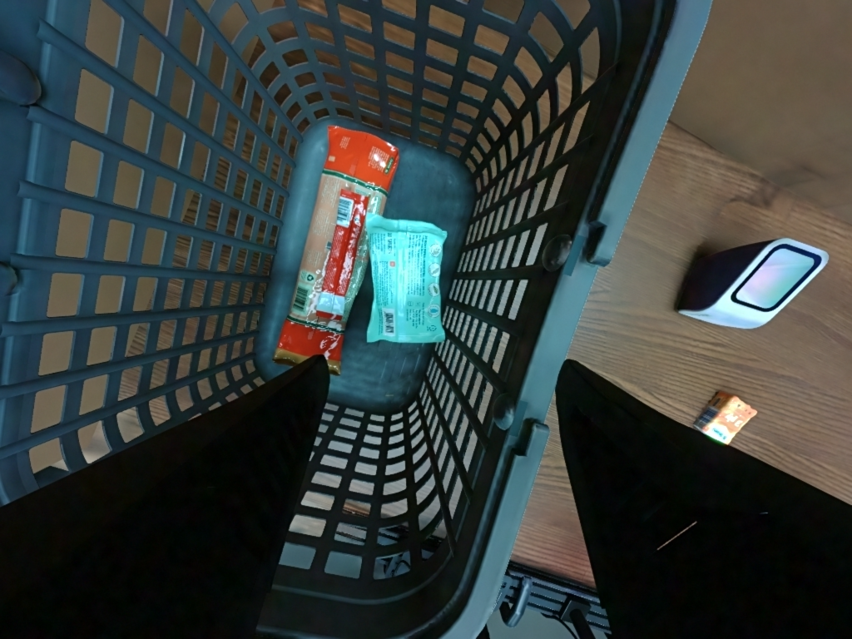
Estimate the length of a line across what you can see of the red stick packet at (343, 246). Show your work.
True size ≈ 15.2 cm
Endpoints: (329, 318), (355, 193)
Size in pixels = √((355 - 329)² + (318 - 193)²) = 128 px
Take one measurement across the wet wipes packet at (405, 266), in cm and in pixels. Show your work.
True size ≈ 12.2 cm
Endpoints: (404, 341), (406, 219)
Size in pixels = √((406 - 404)² + (341 - 219)²) = 122 px
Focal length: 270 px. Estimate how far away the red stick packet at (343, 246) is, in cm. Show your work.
Distance = focal length × true size / size in pixels = 270 × 15.2 / 128 = 32.1 cm
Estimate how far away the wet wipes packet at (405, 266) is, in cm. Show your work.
Distance = focal length × true size / size in pixels = 270 × 12.2 / 122 = 27.0 cm
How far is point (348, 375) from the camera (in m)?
0.381
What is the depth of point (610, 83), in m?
0.140
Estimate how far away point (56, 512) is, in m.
0.035
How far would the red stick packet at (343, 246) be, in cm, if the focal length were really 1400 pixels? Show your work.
Distance = focal length × true size / size in pixels = 1400 × 15.2 / 128 = 166.2 cm
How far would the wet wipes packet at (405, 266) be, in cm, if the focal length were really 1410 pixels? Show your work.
Distance = focal length × true size / size in pixels = 1410 × 12.2 / 122 = 141.0 cm
